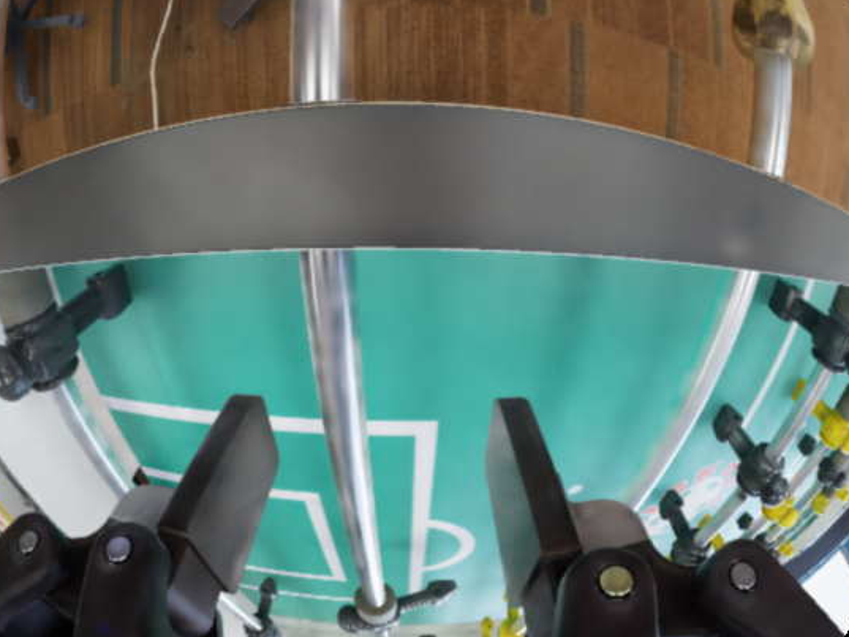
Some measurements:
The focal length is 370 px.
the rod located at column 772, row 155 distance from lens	7.6 centimeters
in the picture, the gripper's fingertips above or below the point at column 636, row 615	above
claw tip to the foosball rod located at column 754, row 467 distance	29.7 centimeters
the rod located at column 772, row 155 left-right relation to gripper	right
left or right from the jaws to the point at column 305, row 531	left
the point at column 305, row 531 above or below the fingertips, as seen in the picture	below
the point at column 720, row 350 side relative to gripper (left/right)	right
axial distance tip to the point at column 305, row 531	13.3 centimeters
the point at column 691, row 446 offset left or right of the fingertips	27.4 centimeters right
